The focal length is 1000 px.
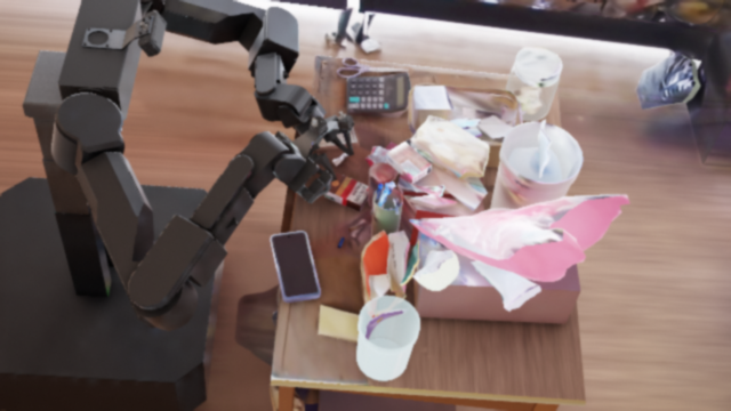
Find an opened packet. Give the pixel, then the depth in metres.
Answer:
(378, 259), 2.035 metres

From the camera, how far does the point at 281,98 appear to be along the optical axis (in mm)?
2062

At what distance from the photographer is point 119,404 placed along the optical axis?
252.3cm

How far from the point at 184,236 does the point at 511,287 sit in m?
0.584

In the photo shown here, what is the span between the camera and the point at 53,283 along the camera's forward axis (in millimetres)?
2563

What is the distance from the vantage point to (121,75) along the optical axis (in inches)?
74.53

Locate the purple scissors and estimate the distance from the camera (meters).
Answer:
[364,67], 2.452 meters

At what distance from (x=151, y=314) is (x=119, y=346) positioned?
2.824 ft

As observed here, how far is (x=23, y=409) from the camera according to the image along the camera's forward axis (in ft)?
8.378

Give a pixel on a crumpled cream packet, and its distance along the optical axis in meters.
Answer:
(450, 155), 2.098 meters

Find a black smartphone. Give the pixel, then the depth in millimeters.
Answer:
(292, 282), 2047 millimeters

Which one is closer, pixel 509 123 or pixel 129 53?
pixel 129 53

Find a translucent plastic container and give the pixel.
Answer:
[392, 346]

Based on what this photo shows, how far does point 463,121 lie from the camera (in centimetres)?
219.6

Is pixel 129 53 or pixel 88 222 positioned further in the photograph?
pixel 88 222

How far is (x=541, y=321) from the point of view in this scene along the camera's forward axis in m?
2.046

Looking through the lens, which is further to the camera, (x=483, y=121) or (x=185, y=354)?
(x=185, y=354)

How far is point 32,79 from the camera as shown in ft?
6.619

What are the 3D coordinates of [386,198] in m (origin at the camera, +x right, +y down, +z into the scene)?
(0.043, -0.015, 2.009)

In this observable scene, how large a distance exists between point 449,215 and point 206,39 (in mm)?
672

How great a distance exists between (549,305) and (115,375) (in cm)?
108.7

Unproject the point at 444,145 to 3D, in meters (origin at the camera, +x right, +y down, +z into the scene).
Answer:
(0.169, -0.128, 2.119)
